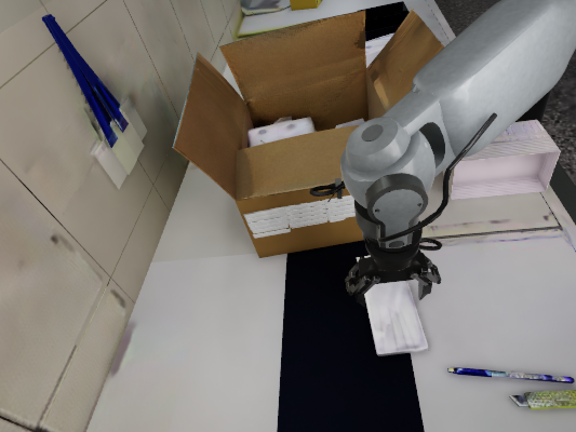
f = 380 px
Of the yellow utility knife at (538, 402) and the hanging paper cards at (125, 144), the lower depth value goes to the yellow utility knife.
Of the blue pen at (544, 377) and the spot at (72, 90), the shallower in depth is the blue pen at (544, 377).
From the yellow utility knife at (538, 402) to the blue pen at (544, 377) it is 4 centimetres.
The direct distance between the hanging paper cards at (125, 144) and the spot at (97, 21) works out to 23 centimetres.
